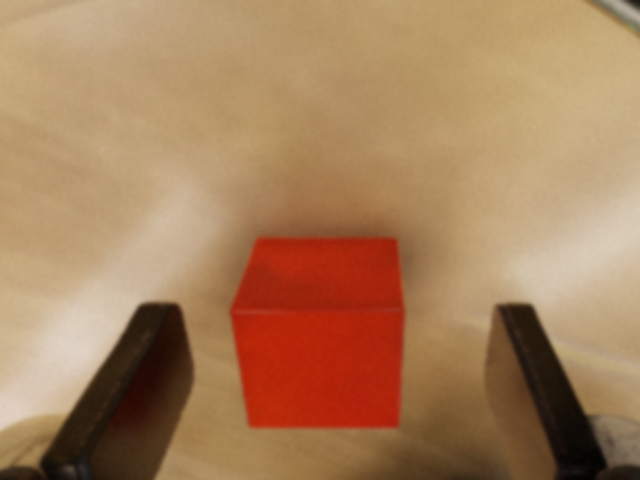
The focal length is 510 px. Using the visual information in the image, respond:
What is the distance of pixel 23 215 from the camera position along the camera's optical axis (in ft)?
0.40

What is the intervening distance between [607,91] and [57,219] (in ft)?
0.40

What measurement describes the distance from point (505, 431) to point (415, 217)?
47 mm

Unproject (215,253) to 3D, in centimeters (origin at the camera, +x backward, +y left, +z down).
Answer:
(-12.3, 2.4, 0.3)

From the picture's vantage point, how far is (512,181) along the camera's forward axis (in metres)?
0.11

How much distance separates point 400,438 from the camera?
152 mm

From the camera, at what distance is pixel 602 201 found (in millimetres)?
108

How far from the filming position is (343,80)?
9.9cm

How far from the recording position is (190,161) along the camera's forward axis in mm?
111

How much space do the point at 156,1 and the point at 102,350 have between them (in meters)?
0.09

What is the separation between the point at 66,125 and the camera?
0.358ft

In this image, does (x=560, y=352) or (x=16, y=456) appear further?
(x=560, y=352)

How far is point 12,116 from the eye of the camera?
109 mm

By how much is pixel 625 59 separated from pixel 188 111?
0.09 meters

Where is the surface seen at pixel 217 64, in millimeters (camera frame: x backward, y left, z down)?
(-100, 19, -34)
